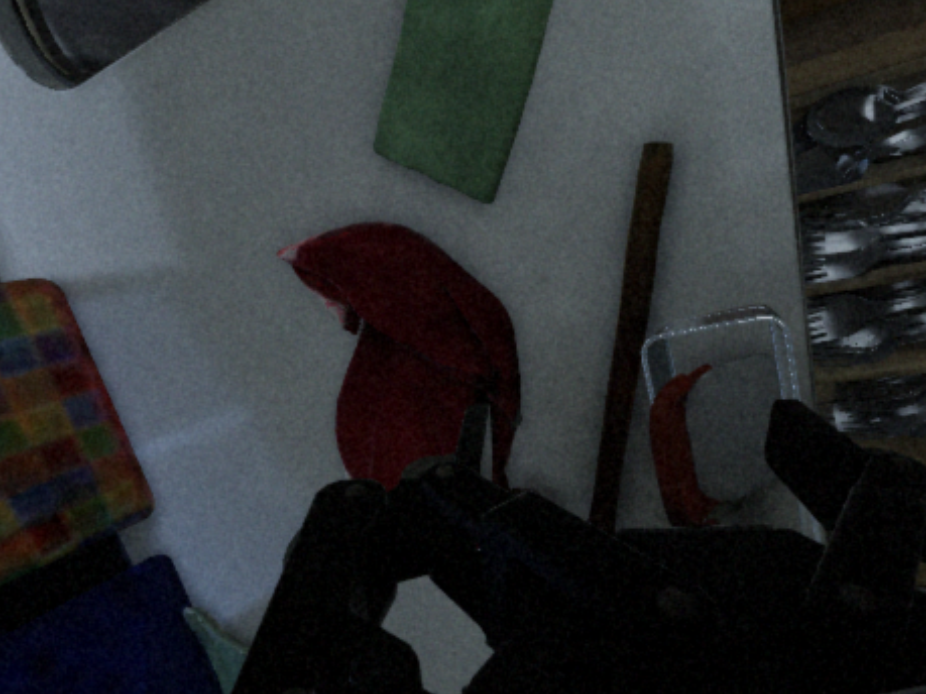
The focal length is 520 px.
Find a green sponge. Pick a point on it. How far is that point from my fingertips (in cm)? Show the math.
Where the fingertips would meet: at (623, 412), depth: about 17.1 cm
Green sponge: at (503, 19), depth: about 24.7 cm
Forward = object depth - fingertip depth = 24.7 - 17.1 = 7.6 cm
Right of the fingertips: about -4.3 cm
Down from the fingertips: about -18.4 cm
Straight-line distance = sqrt(forward^2 + right^2 + down^2) = sqrt(7.6^2 + (-4.3)^2 + (-18.4)^2) = 20.4 cm
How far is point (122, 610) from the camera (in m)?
0.485
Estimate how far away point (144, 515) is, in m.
0.489
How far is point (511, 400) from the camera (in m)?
0.313
